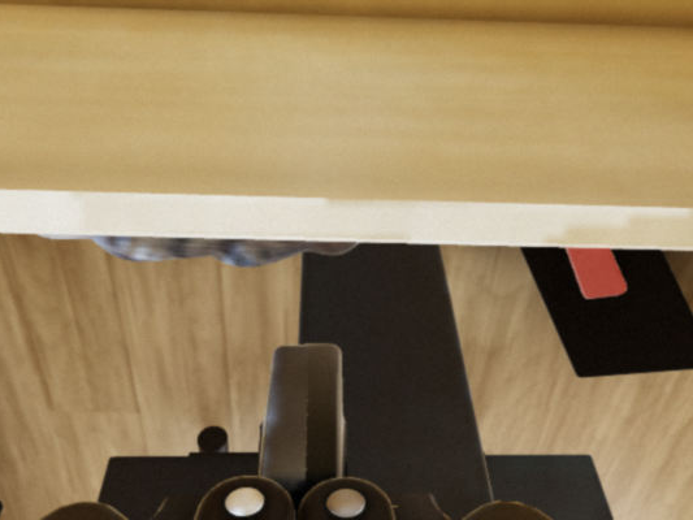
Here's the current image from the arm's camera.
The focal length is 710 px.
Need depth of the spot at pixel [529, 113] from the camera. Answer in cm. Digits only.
17.8
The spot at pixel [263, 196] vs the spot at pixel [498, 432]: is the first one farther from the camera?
No
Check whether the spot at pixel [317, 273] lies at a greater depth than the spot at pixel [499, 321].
No
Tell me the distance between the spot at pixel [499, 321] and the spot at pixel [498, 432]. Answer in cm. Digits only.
33.0
